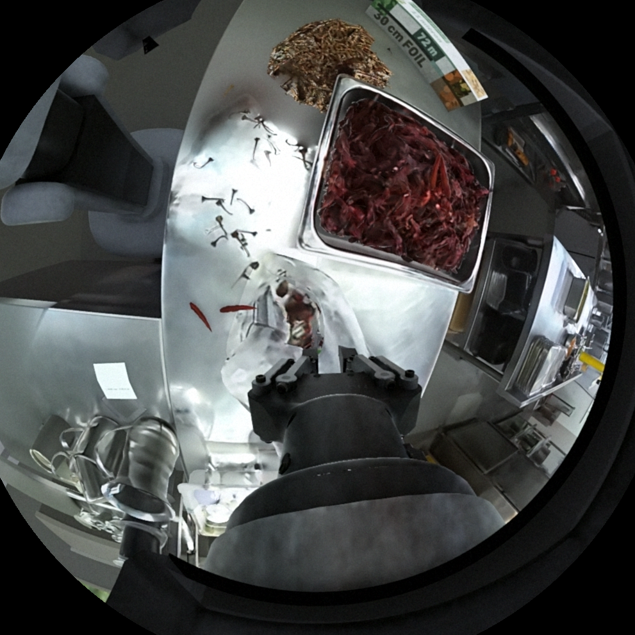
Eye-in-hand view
Camera-to-white paper slip at (116, 382) range? Give it in m. The depth is 0.357 metres.
How much farther away does the spot at (138, 234) sit than the spot at (345, 182)? Give it in m. The spot at (138, 234) is 0.441 metres farther back.
What distance is the spot at (439, 210) from the camera at? Give it in m. About 0.291 metres.
What distance is the steel pot at (145, 496) from the camera at? Give it in m. Estimated at 0.293 metres.
Give the depth of the spot at (277, 443) relative to the camera. Give it in m. Roughly 0.371 metres.
whats closer to the camera the spot at (416, 467) or the spot at (402, 432) The spot at (416, 467) sits closer.
